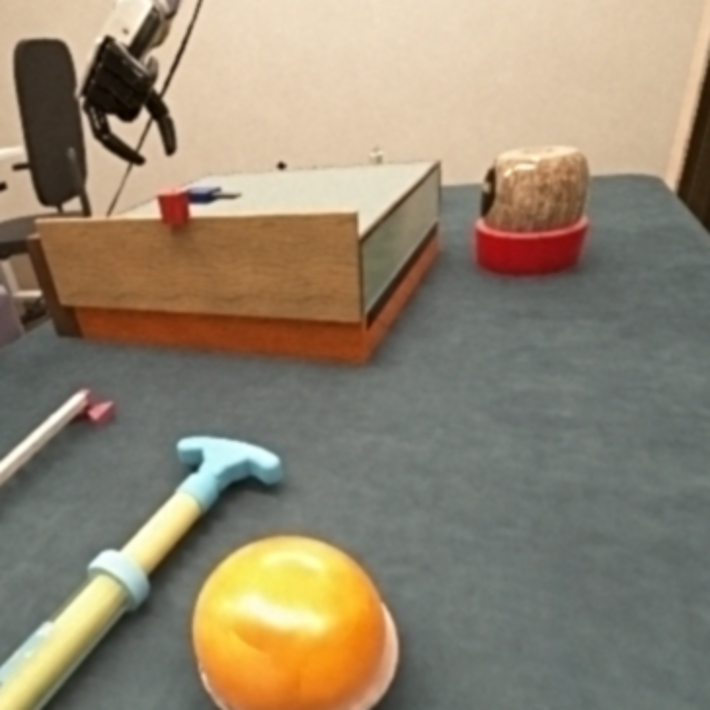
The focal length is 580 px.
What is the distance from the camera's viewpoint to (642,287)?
0.62 metres

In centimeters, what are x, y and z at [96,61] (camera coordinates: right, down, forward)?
(-25.8, -27.8, 55.8)

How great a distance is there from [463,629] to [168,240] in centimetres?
38.7

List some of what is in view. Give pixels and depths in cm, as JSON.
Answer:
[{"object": "jar", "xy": [539, 182], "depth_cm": 62.7}, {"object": "orange ball", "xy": [291, 601], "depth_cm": 20.0}, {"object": "case", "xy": [238, 254], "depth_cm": 48.5}]

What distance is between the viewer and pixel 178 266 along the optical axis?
0.51m

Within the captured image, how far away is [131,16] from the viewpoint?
0.57 m

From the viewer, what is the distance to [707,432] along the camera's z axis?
1.322ft

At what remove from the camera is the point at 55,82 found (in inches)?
83.95

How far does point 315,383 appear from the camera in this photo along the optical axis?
478 mm

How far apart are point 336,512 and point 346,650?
0.14m

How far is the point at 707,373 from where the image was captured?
0.47 metres

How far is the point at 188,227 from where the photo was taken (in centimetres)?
48.7

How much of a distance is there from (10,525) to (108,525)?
67 mm

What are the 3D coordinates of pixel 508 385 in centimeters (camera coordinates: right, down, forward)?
(10.3, 2.8, 46.4)
